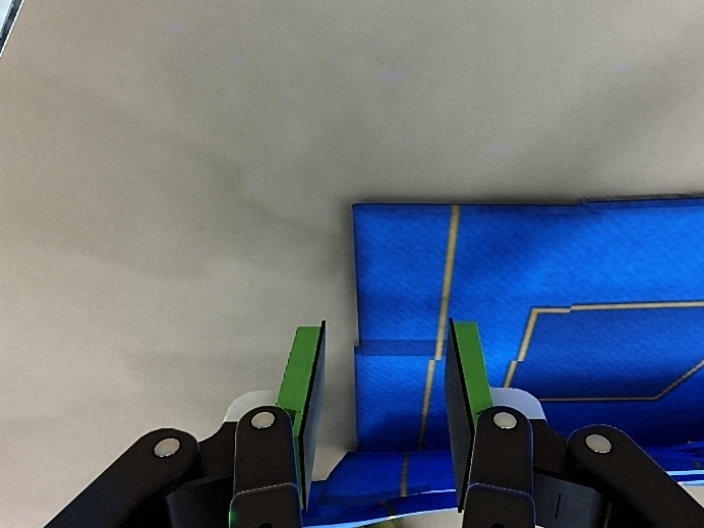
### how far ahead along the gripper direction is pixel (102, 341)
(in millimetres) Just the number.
40

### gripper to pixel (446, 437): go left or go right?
right

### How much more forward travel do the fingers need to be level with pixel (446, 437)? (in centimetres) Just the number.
5.8

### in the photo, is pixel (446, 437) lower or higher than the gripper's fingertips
lower

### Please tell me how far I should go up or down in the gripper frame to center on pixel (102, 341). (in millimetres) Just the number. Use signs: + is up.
-24

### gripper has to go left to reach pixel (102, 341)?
yep

